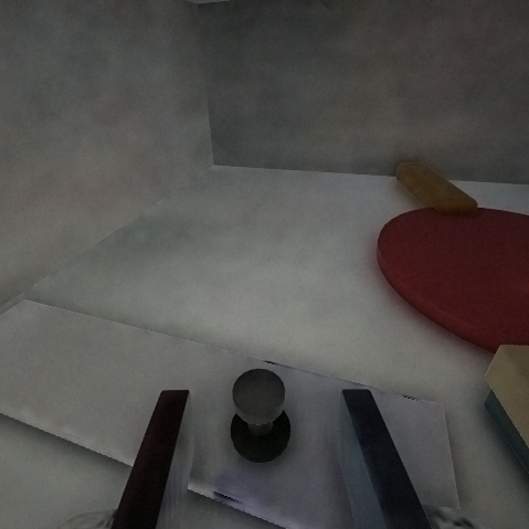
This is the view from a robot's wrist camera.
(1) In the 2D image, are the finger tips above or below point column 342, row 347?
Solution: Below.
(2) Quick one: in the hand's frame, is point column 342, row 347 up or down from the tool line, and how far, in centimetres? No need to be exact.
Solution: down: 2
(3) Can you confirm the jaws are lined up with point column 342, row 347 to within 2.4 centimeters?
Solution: No.
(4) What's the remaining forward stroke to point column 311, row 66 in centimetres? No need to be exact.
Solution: 30
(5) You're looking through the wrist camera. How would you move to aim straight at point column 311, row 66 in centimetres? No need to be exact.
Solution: right: 5 and up: 14
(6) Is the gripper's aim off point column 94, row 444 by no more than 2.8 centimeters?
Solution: No.
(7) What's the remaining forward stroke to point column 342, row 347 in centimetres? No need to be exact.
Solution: 6
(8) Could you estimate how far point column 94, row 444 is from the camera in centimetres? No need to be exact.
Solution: 11
